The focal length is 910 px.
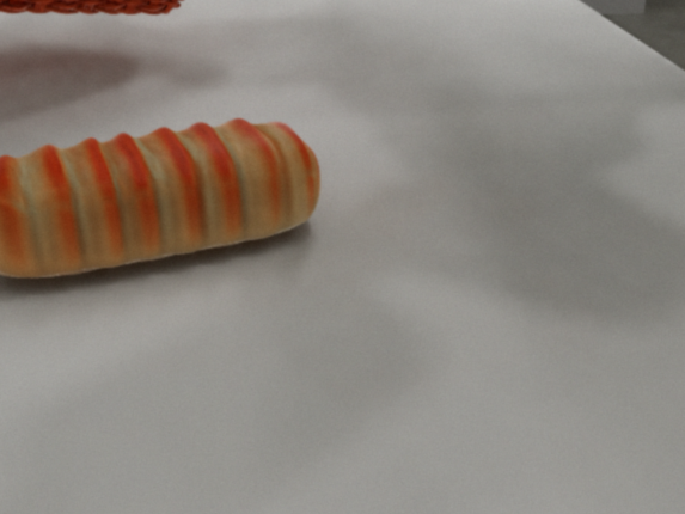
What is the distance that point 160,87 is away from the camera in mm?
570

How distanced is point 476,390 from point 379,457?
4.6 cm

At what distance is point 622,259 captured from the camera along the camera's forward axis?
14.58 inches

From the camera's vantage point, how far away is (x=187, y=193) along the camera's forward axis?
0.35 meters

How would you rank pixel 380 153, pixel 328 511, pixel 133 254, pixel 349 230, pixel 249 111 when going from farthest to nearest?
1. pixel 249 111
2. pixel 380 153
3. pixel 349 230
4. pixel 133 254
5. pixel 328 511

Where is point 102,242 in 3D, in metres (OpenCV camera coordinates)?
(-0.091, -0.006, 0.342)

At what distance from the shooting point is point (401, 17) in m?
0.73

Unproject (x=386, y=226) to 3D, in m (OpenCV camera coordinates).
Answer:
(0.019, -0.013, 0.397)

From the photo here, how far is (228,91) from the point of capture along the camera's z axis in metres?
0.56

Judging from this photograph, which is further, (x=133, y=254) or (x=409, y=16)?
(x=409, y=16)

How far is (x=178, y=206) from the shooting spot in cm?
34.8

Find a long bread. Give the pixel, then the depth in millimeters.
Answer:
(130, 177), 344 millimeters

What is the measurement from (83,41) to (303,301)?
1.359ft

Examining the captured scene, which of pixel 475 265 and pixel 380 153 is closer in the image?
pixel 475 265

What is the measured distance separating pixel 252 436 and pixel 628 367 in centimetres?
12.7

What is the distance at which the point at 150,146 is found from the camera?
36.5 cm

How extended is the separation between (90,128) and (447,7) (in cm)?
36.4

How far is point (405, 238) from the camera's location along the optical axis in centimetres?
38.7
